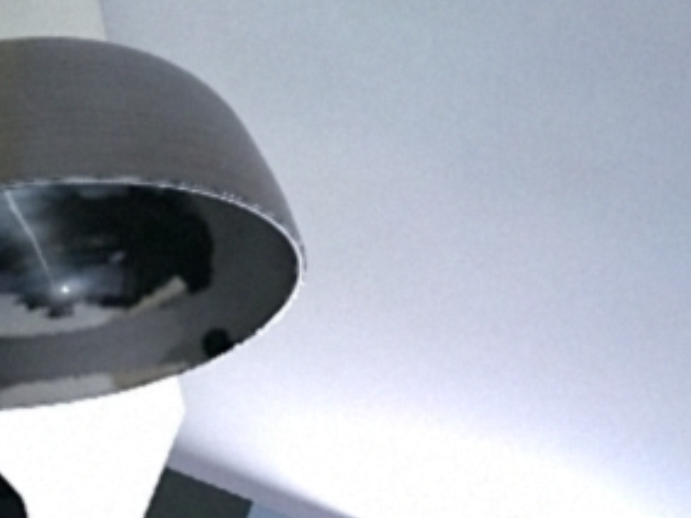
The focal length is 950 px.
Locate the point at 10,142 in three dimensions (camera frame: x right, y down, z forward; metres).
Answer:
(-0.068, -0.024, 0.185)

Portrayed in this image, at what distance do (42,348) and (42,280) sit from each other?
2.3cm

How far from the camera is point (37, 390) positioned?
0.30 m

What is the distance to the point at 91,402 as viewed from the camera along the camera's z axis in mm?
1237

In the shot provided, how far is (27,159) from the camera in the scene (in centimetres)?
18.3

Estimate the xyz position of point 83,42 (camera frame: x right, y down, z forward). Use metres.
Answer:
(-0.061, -0.050, 0.213)

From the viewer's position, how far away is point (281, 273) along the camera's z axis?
268mm

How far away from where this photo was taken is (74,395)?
0.983ft

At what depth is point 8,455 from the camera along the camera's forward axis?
0.95 m

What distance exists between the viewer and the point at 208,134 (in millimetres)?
213

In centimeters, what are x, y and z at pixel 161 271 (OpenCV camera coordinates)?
(-6.0, 0.4, 30.4)

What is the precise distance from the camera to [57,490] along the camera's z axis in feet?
3.98

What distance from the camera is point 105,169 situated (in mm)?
188

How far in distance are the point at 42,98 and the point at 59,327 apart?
12.9 centimetres
